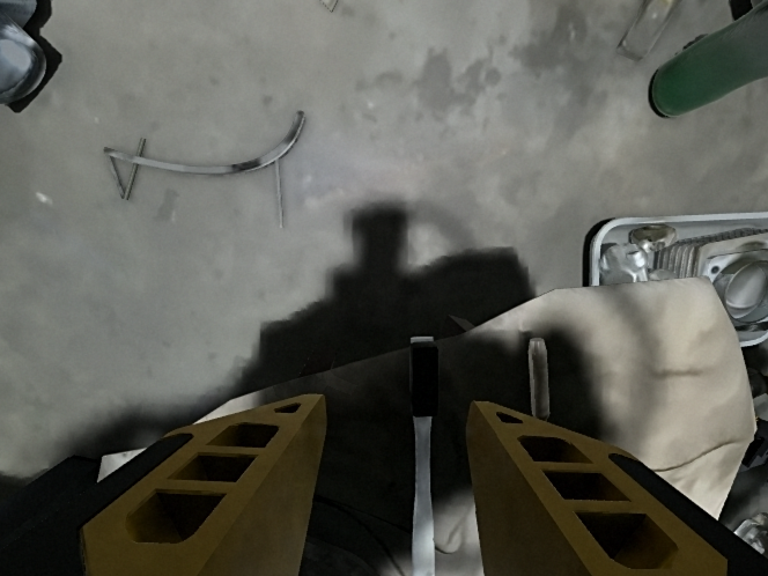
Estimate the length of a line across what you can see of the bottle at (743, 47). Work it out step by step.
Actual span ≈ 6.0 cm
Edges: (732, 21), (757, 79)
Span in the image = √((757 − 732)² + (79 − 21)²) = 63 px
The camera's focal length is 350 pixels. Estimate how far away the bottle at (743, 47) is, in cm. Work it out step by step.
Depth = focal length × actual span ÷ span in the image = 350 × 6.0 ÷ 63 = 33.3 cm
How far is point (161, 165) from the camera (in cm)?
40.7
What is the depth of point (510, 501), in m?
0.067
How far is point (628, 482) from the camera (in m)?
0.060
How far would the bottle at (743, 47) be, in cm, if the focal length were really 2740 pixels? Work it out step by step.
Depth = focal length × actual span ÷ span in the image = 2740 × 6.0 ÷ 63 = 261.0 cm
